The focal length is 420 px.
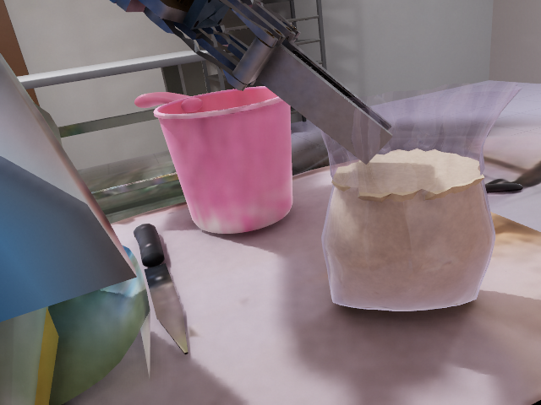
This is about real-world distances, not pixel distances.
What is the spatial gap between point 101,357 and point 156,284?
0.095m

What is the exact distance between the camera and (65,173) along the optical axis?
0.115 m

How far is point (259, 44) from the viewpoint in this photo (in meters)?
0.206

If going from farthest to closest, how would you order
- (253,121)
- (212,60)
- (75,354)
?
1. (253,121)
2. (75,354)
3. (212,60)

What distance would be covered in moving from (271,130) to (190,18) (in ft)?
0.636

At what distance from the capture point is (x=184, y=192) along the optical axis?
17.89 inches

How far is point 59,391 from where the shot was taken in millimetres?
263

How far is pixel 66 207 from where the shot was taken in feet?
0.363

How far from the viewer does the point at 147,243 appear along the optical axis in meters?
0.421

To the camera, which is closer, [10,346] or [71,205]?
[71,205]

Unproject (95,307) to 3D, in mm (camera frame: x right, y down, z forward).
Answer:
(-138, 83, 333)

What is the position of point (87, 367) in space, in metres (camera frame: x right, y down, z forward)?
(-0.117, 0.106, 0.271)

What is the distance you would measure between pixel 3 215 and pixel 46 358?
0.196 m

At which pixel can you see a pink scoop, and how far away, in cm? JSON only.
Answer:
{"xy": [220, 159], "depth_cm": 40.3}

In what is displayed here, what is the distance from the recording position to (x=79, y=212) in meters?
0.112

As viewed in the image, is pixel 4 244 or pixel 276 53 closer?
pixel 4 244

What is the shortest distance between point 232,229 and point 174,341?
0.526 feet

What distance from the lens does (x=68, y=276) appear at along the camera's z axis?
4.59 inches

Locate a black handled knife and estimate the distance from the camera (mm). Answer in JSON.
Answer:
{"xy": [163, 305], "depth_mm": 336}
